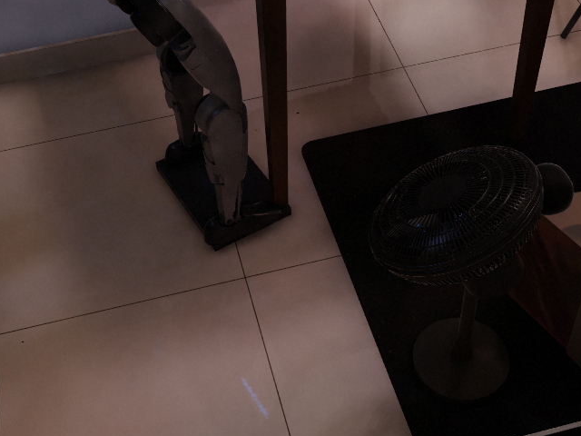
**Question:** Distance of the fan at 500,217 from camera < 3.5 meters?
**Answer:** yes

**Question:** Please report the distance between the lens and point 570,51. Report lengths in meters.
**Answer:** around 2.82 meters

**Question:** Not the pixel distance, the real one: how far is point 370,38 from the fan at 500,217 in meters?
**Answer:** around 1.28 meters

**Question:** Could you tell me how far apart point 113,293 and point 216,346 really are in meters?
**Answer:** around 0.30 meters

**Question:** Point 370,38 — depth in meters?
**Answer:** around 2.90 meters

